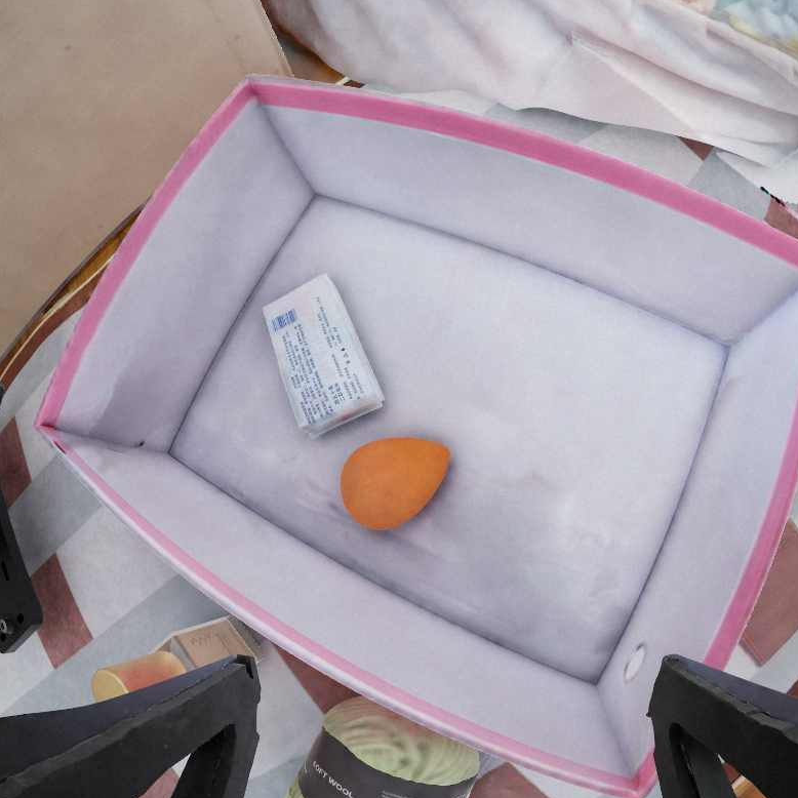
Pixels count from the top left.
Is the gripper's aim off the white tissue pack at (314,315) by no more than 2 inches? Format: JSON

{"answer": false}

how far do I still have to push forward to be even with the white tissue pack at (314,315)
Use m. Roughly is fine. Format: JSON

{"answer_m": 0.19}

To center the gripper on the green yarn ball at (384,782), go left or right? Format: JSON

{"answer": "left"}

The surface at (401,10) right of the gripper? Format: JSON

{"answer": false}

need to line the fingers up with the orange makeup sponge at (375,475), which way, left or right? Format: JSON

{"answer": "left"}

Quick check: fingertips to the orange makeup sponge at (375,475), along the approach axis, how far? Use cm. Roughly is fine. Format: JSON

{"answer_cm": 14}

